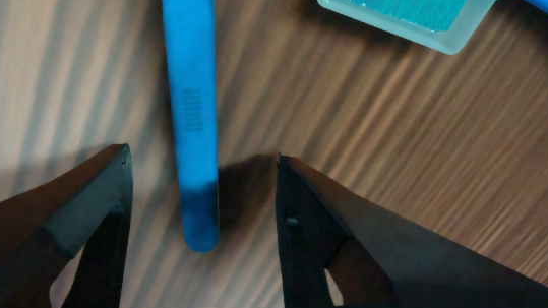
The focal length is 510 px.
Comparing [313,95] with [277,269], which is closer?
[313,95]

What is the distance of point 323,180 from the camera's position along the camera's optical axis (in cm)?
10.9

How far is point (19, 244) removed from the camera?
0.065 m

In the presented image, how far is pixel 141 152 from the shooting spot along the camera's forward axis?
140mm

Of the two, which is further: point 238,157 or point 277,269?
point 277,269

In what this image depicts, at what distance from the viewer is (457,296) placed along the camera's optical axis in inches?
2.36

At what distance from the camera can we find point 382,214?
87 mm

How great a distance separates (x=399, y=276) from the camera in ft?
0.203

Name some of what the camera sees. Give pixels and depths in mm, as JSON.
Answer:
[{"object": "blue razor", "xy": [197, 9], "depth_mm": 102}]

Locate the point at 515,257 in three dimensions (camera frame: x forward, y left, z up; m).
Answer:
(0.168, -0.076, -0.033)

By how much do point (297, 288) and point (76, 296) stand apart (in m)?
0.049

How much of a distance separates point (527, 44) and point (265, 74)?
0.064m

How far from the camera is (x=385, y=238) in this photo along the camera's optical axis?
7.5cm

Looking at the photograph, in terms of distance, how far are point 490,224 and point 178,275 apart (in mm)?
98

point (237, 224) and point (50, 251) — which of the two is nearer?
point (50, 251)

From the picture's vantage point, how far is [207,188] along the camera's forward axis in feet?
0.435

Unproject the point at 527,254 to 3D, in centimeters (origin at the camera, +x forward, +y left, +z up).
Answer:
(16.7, -7.9, -3.2)

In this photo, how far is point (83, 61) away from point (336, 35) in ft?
0.206
